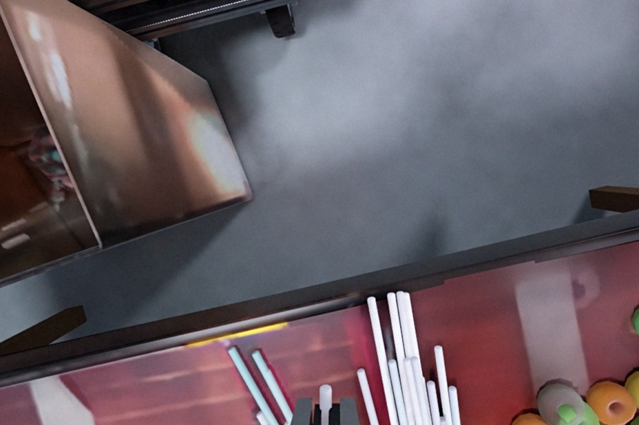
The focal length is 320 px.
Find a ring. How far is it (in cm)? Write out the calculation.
Pixel: (560, 391)
Endpoints: (546, 421), (575, 392)
Span in pixels = √((575 − 546)² + (421 − 392)²) = 41 px
Real span ≈ 1.8 cm
Depth = focal length × real span / span in pixels = 320 × 1.8 / 41 = 14.0 cm
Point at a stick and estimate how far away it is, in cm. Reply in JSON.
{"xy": [365, 388], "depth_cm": 14.1}
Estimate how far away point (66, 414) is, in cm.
15.1
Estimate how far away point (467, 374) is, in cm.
14.4
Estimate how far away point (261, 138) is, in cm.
78.2
